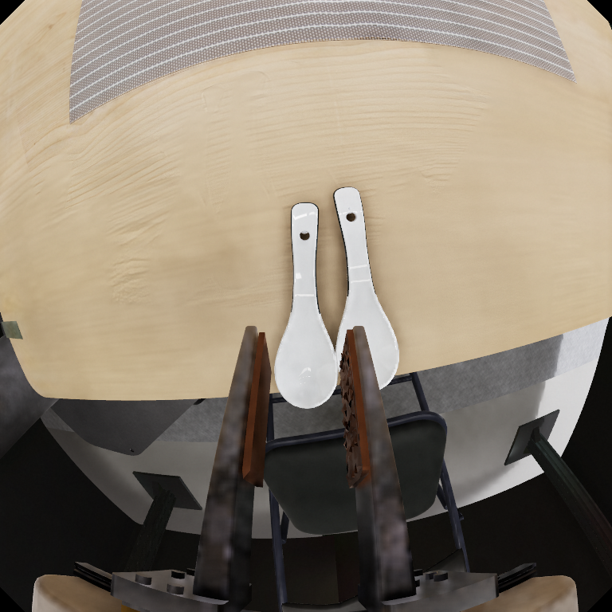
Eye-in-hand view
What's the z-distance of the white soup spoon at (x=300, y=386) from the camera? 20 cm
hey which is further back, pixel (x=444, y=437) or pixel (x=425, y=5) pixel (x=444, y=437)
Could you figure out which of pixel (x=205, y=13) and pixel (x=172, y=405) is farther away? pixel (x=172, y=405)
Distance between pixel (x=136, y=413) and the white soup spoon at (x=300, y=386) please 52 cm
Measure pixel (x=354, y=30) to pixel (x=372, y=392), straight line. 22 cm
